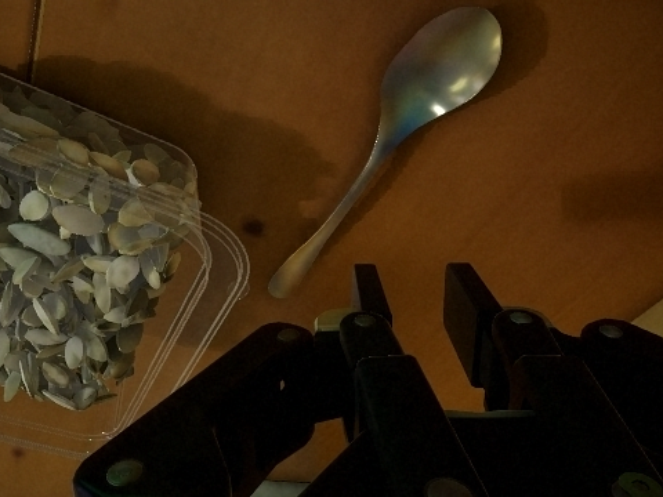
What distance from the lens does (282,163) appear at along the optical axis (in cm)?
23.3

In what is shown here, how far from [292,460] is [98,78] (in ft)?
1.020

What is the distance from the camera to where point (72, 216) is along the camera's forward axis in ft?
0.601

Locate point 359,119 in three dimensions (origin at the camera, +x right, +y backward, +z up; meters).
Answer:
(0.011, -0.219, 0.051)

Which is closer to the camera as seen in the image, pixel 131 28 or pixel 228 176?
pixel 131 28

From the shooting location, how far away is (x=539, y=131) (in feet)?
0.732

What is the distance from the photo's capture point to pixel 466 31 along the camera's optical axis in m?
0.184

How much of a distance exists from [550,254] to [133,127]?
198 millimetres

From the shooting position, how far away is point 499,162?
233 mm

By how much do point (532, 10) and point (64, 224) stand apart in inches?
6.86

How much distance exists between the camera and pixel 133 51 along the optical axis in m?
0.200

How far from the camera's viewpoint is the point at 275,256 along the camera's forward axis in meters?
0.270

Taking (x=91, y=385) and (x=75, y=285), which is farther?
(x=91, y=385)

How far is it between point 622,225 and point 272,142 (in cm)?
16.3

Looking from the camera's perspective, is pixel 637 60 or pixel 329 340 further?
pixel 637 60

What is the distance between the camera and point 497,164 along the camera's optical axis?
23.4cm

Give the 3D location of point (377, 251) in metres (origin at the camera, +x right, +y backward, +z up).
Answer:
(0.022, -0.268, -0.002)
